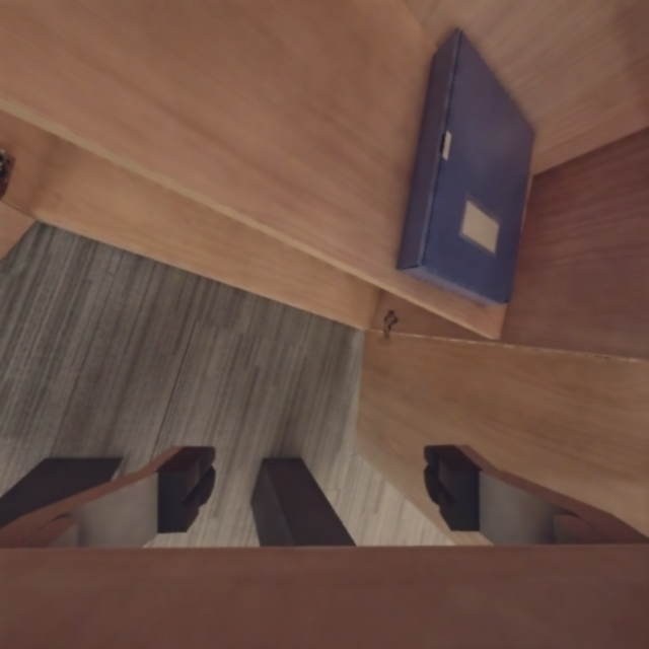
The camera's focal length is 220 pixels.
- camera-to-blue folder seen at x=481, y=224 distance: 13.1 in.
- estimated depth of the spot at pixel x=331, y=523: 21.0 in.
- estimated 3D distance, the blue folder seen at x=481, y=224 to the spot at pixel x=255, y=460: 32.9 in.
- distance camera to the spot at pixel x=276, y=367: 28.9 in.
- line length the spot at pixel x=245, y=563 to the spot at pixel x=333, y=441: 36.0 in.
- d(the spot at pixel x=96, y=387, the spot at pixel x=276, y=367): 17.1 in.
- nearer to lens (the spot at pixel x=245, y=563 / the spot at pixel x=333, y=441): The spot at pixel x=245, y=563.
